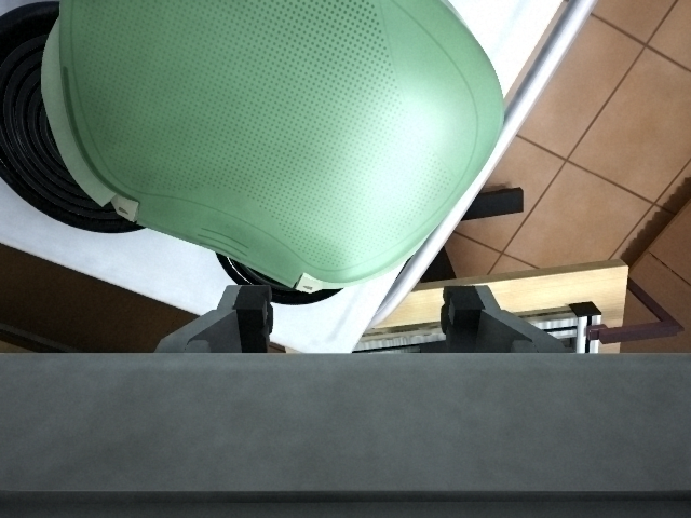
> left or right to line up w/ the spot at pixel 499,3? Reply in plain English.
Right, I think.
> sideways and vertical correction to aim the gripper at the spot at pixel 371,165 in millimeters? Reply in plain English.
13 mm to the right and 4 mm up, then it's aligned.
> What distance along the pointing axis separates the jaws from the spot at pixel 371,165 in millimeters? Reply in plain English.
It's 148 mm.
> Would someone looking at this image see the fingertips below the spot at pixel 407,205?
Yes.
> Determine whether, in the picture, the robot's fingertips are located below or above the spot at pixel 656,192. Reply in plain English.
In the picture, the robot's fingertips are below the spot at pixel 656,192.
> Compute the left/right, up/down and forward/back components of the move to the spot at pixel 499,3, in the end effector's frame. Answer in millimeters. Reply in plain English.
The hand-frame displacement from the fingertips to the spot at pixel 499,3 is 147 mm to the right, 97 mm up and 381 mm forward.
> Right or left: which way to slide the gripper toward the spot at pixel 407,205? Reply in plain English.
Right, I think.
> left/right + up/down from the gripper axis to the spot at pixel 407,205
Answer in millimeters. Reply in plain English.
The sideways and vertical offset from the gripper's axis to the spot at pixel 407,205 is 37 mm to the right and 24 mm down.
